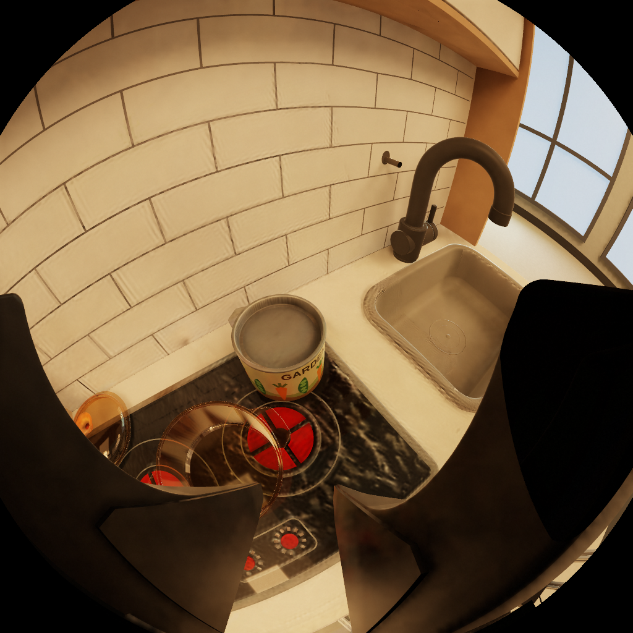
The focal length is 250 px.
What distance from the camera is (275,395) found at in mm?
183

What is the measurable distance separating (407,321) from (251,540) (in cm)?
32.0

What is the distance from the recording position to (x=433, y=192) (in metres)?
0.31

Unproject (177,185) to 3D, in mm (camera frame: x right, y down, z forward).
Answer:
(-91, -86, 132)

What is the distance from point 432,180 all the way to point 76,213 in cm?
31.3

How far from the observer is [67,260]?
0.348 feet

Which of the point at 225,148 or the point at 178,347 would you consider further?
the point at 178,347

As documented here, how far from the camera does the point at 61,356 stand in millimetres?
135

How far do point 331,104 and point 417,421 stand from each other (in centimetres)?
26.6

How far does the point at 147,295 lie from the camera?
0.17m

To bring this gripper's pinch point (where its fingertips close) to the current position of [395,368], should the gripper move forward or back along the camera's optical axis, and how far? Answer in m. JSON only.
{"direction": "forward", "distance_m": 0.121}

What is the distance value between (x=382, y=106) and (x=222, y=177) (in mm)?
161

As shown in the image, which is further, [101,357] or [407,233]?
[407,233]

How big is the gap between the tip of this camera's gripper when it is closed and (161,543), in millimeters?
81

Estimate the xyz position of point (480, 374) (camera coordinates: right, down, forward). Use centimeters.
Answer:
(21.3, 7.5, 27.3)

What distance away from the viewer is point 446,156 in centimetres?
19.1

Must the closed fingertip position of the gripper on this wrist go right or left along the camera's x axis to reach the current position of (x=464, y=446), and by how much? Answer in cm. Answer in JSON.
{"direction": "right", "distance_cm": 2.0}

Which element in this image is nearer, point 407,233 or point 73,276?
point 73,276

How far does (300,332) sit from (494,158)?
24.2 centimetres

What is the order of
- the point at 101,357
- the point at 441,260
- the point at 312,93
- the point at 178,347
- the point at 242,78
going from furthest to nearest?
the point at 441,260 → the point at 178,347 → the point at 101,357 → the point at 312,93 → the point at 242,78

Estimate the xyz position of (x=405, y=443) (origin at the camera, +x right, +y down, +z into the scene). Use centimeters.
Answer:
(6.9, 9.8, 16.8)

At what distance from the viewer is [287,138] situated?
0.15m

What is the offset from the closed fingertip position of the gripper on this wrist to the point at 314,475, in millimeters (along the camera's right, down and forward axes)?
(7, 35, 62)

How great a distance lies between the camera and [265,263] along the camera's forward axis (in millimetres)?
227

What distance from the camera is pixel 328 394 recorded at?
0.644 feet

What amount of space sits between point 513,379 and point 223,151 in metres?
0.18

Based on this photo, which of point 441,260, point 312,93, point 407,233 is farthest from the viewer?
point 441,260
